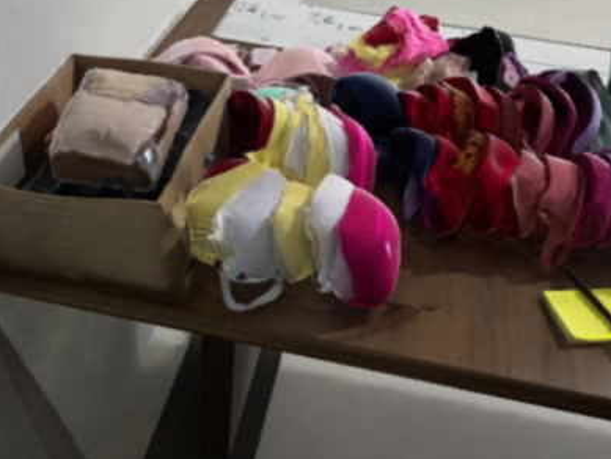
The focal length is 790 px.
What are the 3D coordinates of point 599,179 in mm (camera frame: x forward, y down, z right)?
(965, -60, 353)

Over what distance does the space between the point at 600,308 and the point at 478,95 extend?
34.5 centimetres

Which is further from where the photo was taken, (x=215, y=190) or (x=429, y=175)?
(x=429, y=175)

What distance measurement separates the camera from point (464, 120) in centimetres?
108.3

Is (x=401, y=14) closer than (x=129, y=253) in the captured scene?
No

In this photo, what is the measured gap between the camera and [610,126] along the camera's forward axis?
1148 millimetres

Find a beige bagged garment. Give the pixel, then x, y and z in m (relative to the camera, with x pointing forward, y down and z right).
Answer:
(135, 142), at (0.870, -0.097, -0.189)

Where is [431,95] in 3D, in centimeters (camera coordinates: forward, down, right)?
(116.9, -19.8, 18.5)

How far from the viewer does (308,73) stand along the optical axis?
1197 millimetres

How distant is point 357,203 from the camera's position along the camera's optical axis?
2.852 feet

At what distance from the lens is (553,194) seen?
0.962m

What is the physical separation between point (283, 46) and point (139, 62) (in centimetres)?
40.9

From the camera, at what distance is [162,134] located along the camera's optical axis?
2.971 ft

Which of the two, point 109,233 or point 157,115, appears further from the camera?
point 157,115

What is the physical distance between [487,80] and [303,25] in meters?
0.410

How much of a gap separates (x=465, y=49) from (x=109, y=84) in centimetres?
57.4

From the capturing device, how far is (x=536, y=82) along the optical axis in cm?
110.9

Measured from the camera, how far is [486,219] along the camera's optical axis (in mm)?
973

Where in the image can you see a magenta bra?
[365, 253]
